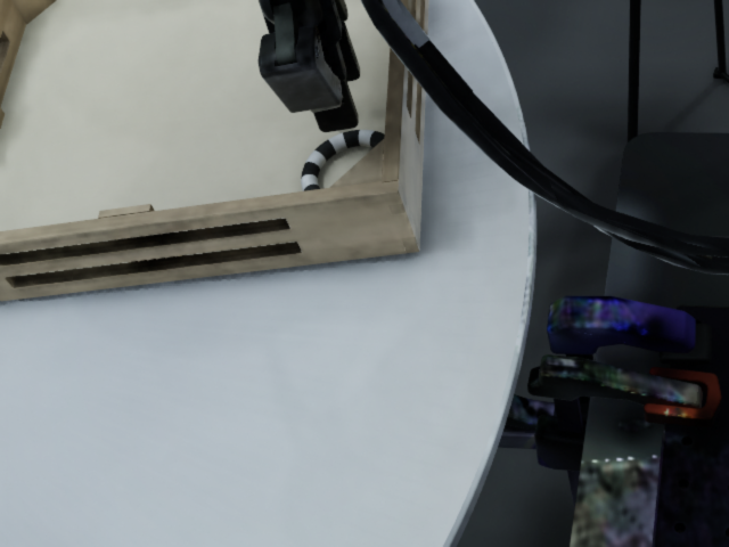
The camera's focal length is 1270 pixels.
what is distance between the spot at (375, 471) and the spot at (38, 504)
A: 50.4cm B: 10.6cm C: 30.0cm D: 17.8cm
D
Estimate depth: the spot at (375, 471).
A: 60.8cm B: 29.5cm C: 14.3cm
A
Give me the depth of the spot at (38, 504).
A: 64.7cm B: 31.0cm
A
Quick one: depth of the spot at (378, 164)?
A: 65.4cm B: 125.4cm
A
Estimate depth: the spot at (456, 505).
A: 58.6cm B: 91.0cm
A
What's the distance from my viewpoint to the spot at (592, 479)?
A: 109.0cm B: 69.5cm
B
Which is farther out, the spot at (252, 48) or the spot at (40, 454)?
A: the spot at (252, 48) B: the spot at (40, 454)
A
